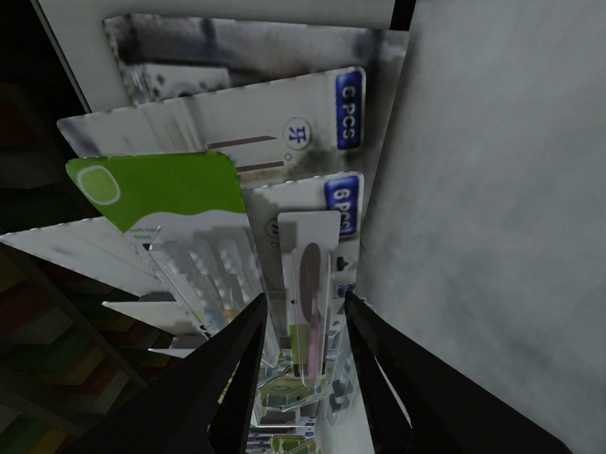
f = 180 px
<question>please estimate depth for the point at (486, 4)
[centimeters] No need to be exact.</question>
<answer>Roughly 8 centimeters from the viewpoint.</answer>
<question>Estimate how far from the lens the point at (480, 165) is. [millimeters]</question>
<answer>80 millimeters, roughly.</answer>
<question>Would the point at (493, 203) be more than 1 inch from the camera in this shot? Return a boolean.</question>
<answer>True</answer>
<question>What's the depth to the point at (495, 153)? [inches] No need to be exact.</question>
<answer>3 inches or so.</answer>
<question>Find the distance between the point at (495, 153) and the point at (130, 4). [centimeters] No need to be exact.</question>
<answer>Best guess: 25 centimeters.</answer>
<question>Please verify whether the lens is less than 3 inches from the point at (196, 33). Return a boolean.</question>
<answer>False</answer>
